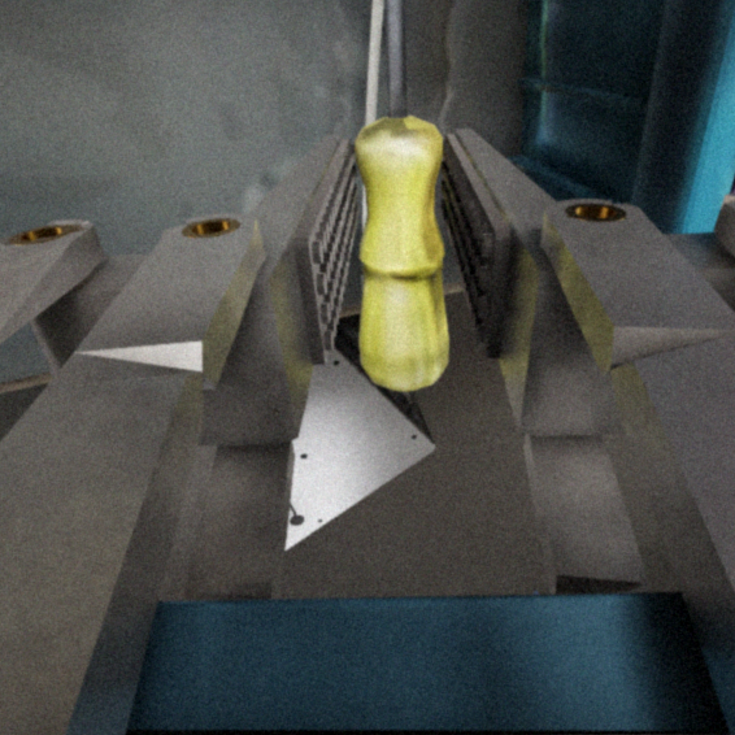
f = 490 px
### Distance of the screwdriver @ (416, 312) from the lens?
~13.2 cm

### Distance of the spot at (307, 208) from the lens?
~7.3 cm

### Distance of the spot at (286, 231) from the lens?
~6.4 cm

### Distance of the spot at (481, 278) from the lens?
~6.8 cm

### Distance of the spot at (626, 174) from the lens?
~12.7 cm

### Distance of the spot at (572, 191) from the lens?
~14.4 cm

